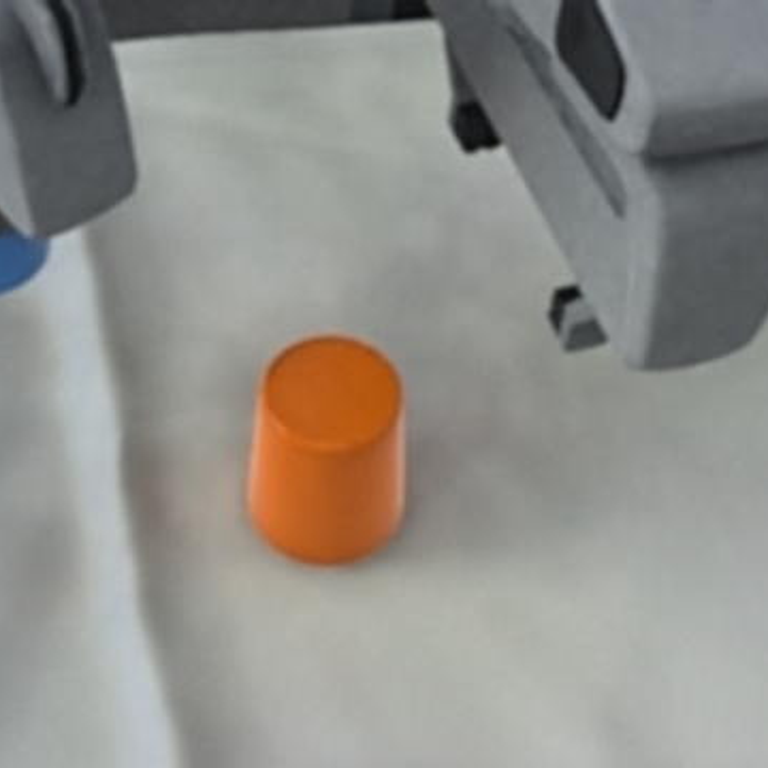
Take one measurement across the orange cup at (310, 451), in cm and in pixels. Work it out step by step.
Physical size ≈ 5.6 cm
Edge pixels: (254, 451), (403, 451)
Apparent size = 403 − 254 = 149 px
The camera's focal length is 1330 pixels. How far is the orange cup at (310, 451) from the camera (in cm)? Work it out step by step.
Depth = focal length × physical size / apparent size = 1330 × 5.6 / 149 = 50.0 cm
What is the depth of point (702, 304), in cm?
34.4
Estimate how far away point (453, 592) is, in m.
0.533
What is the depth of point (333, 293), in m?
0.616
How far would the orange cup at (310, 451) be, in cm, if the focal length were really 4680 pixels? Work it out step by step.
Depth = focal length × physical size / apparent size = 4680 × 5.6 / 149 = 175.9 cm
